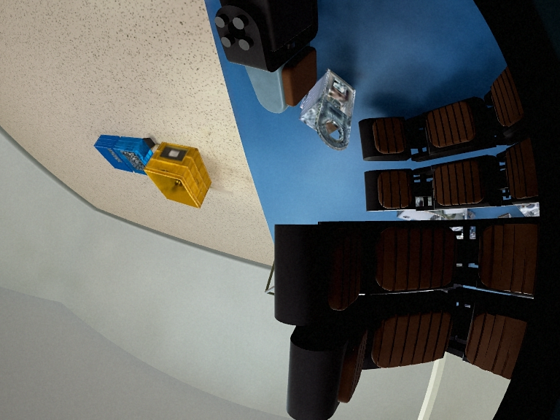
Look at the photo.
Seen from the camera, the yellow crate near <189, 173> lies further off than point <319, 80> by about 165.6 cm.
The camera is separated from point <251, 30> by 5.1 cm.
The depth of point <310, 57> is 7.2 cm.
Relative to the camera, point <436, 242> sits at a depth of 5.7 cm.
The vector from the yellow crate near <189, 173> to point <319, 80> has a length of 181.3 cm.
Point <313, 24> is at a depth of 6.8 cm.
